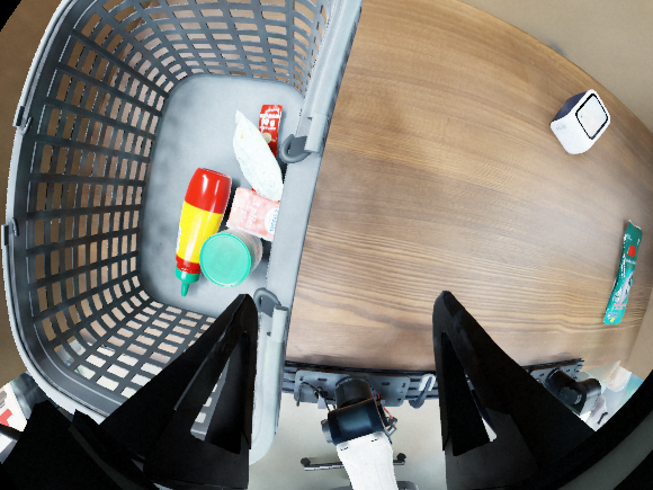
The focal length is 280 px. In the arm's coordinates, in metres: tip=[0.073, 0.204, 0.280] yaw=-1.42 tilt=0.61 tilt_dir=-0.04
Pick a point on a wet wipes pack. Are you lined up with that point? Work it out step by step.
Wet wipes pack: pixel (253, 154)
Where the gripper would land if lowered straight down: (323, 228)
Gap right in the picture ~ -0.086 m
Gap up in the picture ~ 0.099 m
Picture right, in the arm's axes = (cos(yaw), sin(yaw)) = (cos(-1.42), sin(-1.42)) = (0.150, -0.989)
Picture up, in the arm's axes = (-sin(yaw), cos(yaw)) = (0.989, 0.150)
Move = gap right * picture right + gap up * picture up = -0.086 * (0.150, -0.989) + 0.099 * (0.989, 0.150) = (0.085, 0.100) m
Goal = tip + move = (0.073, 0.204) + (0.085, 0.100) = (0.158, 0.304) m
Length of the move = sqrt(0.085**2 + 0.100**2) = 0.131 m
Lined up (within 0.02 m)? 0.131 >= 0.02, so no
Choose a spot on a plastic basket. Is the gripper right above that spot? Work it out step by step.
Plastic basket: pixel (211, 116)
Where the gripper would land if lowered straight down: (323, 228)
Gap right in the picture ~ -0.170 m
Gap up in the picture ~ 0.175 m
Picture right, in the arm's axes = (cos(yaw), sin(yaw)) = (cos(-1.42), sin(-1.42)) = (0.150, -0.989)
Picture up, in the arm's axes = (-sin(yaw), cos(yaw)) = (0.989, 0.150)
Move = gap right * picture right + gap up * picture up = -0.170 * (0.150, -0.989) + 0.175 * (0.989, 0.150) = (0.148, 0.194) m
Goal = tip + move = (0.073, 0.204) + (0.148, 0.194) = (0.221, 0.398) m
Length of the move = sqrt(0.148**2 + 0.194**2) = 0.244 m
Lined up (within 0.02 m)? 0.244 >= 0.02, so no
